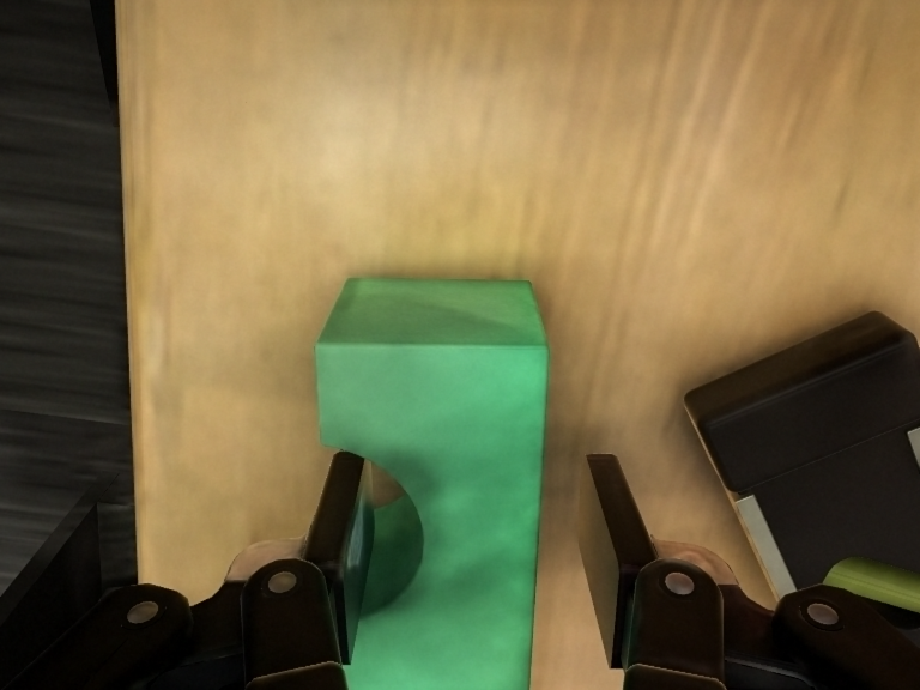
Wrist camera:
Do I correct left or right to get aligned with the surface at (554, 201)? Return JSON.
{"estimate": "right"}

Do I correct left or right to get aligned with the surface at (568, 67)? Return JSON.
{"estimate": "right"}

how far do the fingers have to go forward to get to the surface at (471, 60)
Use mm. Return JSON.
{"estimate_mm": 12}

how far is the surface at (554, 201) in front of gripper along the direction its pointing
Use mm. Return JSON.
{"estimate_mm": 12}

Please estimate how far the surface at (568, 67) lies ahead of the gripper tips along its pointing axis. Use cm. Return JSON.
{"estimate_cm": 1.2}

